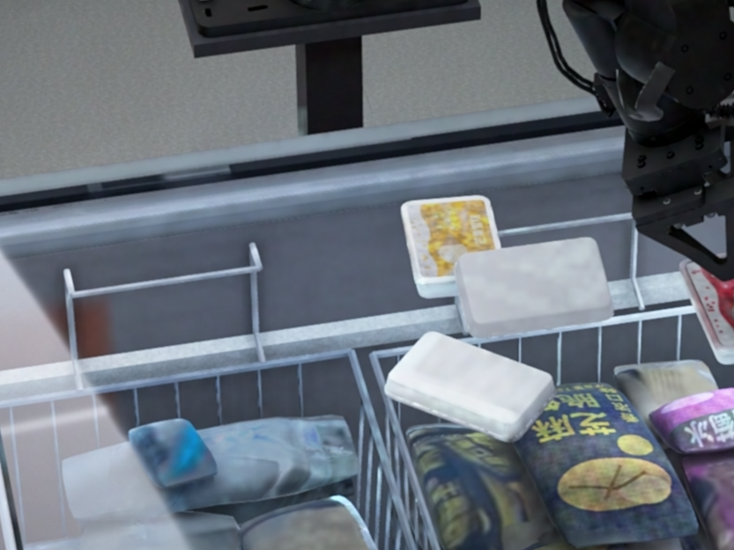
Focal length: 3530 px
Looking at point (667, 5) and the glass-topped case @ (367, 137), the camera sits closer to point (667, 5).
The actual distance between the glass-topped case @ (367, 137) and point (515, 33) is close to 142 cm.
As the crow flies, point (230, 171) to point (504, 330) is 27 cm.
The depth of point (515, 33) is 389 cm.
